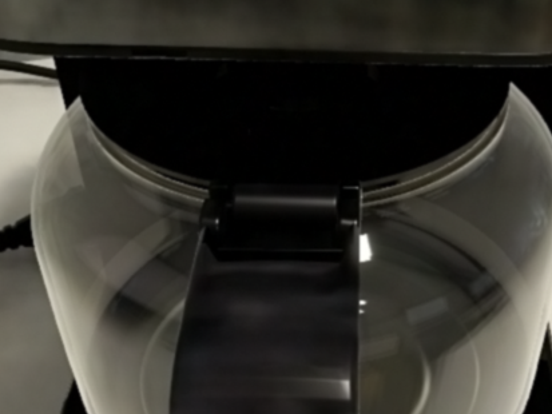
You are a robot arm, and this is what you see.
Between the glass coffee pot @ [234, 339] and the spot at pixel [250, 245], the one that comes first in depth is the glass coffee pot @ [234, 339].
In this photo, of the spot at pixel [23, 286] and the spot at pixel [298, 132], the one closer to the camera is the spot at pixel [298, 132].
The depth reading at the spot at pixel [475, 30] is 5.0 inches.
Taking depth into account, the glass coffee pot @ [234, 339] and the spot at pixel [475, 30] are 2.2 inches apart.
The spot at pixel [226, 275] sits 5.2 inches from the camera.
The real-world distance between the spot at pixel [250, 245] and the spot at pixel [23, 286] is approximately 9.2 inches.
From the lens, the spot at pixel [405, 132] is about 6.6 inches away.
